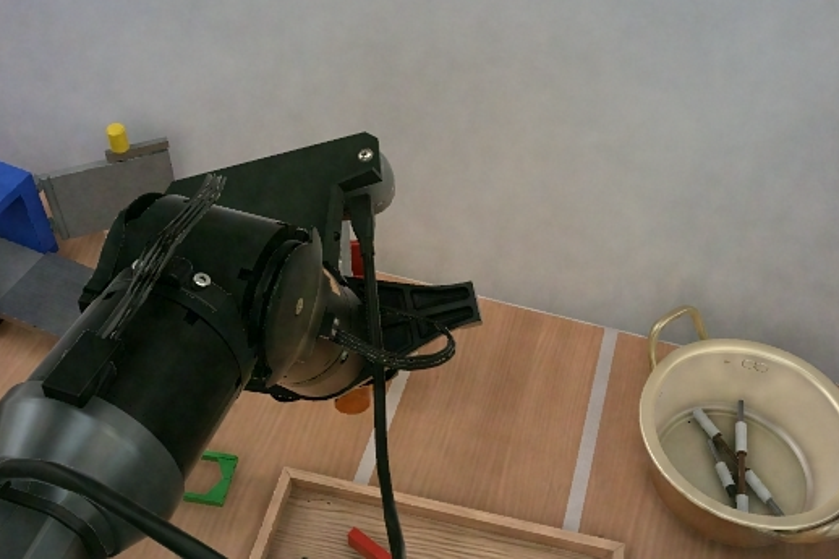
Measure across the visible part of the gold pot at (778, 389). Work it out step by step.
Physical size ≈ 15.8 cm
Edge pixels: (736, 338), (772, 544)
Apparent size = √((772 - 736)² + (544 - 338)²) = 209 px
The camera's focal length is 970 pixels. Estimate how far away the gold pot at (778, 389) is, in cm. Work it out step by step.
Distance = focal length · physical size / apparent size = 970 · 15.8 / 209 = 73.3 cm
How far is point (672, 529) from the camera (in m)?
0.735
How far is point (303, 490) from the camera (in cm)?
73.5
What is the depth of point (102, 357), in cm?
27.6
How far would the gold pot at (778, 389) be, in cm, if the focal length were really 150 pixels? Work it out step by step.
Distance = focal length · physical size / apparent size = 150 · 15.8 / 209 = 11.3 cm
